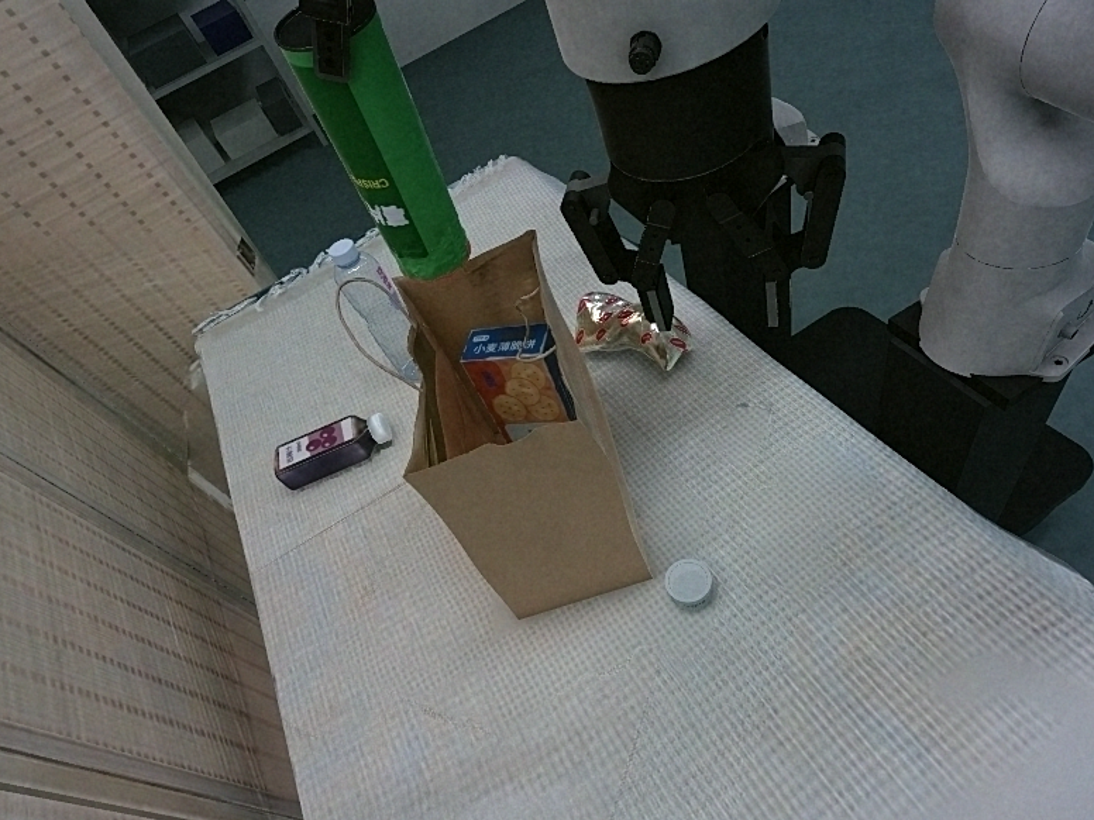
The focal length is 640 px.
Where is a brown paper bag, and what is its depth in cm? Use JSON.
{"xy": [543, 507], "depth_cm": 56.0}
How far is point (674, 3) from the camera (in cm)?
21.2
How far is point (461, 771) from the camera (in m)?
0.63
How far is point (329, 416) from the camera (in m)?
0.99
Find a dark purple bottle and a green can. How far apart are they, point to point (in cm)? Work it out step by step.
Dark purple bottle: pixel (306, 464), depth ≈ 87.9 cm
Green can: pixel (396, 181), depth ≈ 48.5 cm
Offset across the image ≈ 32.2 cm
Depth offset = 87.9 - 48.5 = 39.4 cm
Total distance = √(offset across the image² + depth offset²) = √(32.2² + 39.4²) = 50.9 cm
